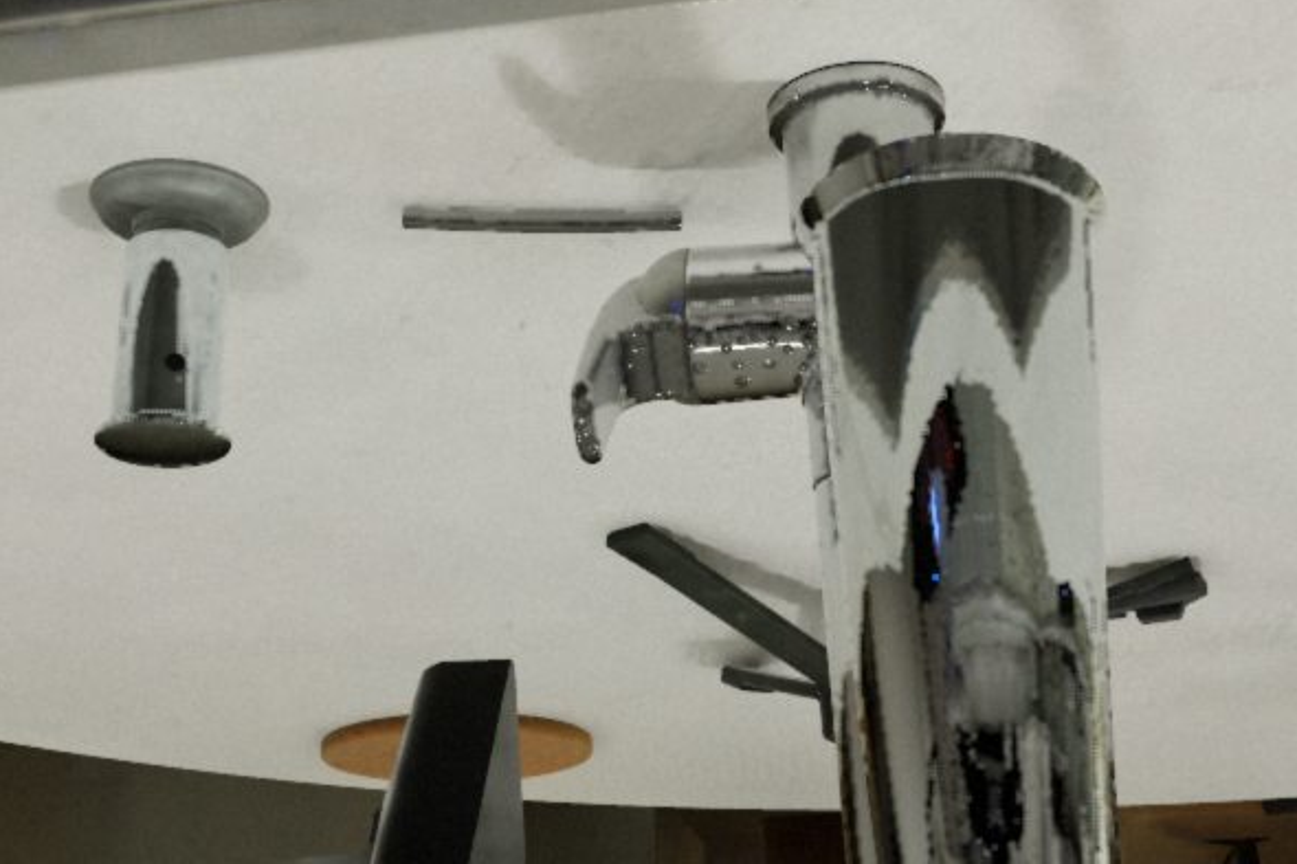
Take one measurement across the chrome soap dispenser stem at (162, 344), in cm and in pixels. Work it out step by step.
Actual size ≈ 6.9 cm
Edge pixels: (162, 229), (162, 467)
Size in pixels = 467 − 229 = 238 px
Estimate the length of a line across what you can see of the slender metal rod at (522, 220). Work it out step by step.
Actual size ≈ 8.6 cm
Edge pixels: (402, 220), (683, 222)
Size in pixels = √((683 − 402)² + (222 − 220)²) = 281 px
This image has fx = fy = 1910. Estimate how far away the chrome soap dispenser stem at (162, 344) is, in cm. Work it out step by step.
Distance from the camera = focal length × actual size ÷ size in pixels = 1910 × 6.9 ÷ 238 = 55.4 cm
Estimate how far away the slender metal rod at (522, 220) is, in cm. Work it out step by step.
Distance from the camera = focal length × actual size ÷ size in pixels = 1910 × 8.6 ÷ 281 = 58.5 cm
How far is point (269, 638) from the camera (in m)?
1.036
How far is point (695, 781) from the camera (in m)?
1.455
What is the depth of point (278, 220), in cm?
59.3
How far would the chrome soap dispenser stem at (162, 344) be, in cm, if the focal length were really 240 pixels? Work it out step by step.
Distance from the camera = focal length × actual size ÷ size in pixels = 240 × 6.9 ÷ 238 = 7.0 cm
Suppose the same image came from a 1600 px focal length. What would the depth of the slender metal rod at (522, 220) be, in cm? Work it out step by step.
Distance from the camera = focal length × actual size ÷ size in pixels = 1600 × 8.6 ÷ 281 = 49.0 cm
